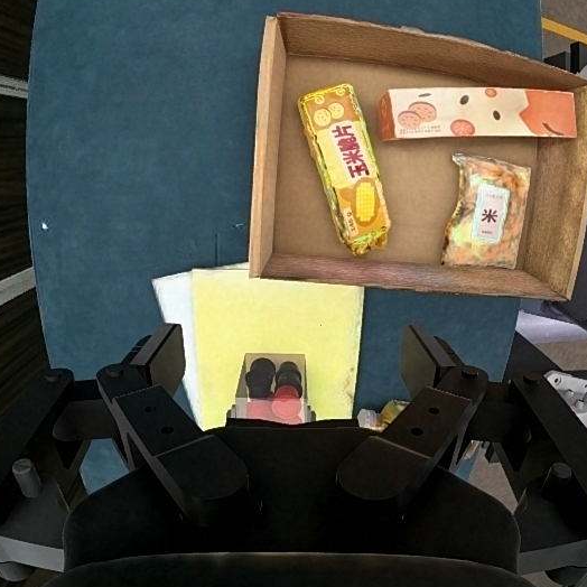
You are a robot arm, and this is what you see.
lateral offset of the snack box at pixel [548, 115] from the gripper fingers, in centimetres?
right by 28.0
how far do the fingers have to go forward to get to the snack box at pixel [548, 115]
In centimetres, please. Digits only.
23.7
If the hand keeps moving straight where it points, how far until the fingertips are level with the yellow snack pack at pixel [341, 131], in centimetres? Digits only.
27.3
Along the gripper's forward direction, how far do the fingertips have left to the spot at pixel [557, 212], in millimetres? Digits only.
265
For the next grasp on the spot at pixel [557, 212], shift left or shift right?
right
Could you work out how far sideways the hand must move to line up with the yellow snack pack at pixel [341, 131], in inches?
right by 2.0
